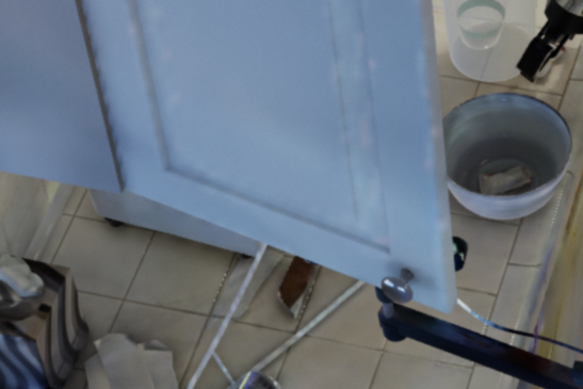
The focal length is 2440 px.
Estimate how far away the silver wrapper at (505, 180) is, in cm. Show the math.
Real size ≈ 6.7 cm
Edges: (479, 187), (531, 175)
Size in the image = √((531 − 479)² + (187 − 175)²) = 53 px
Depth = focal length × real size ÷ size in the image = 2440 × 6.7 ÷ 53 = 308.5 cm
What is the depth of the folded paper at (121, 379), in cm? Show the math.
Real size ≈ 10.8 cm
Edges: (87, 379), (176, 379)
Size in the image = 176 − 87 = 89 px
Depth = focal length × real size ÷ size in the image = 2440 × 10.8 ÷ 89 = 296.1 cm
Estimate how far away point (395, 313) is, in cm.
268.4
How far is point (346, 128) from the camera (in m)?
2.22
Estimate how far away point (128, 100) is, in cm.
236.7
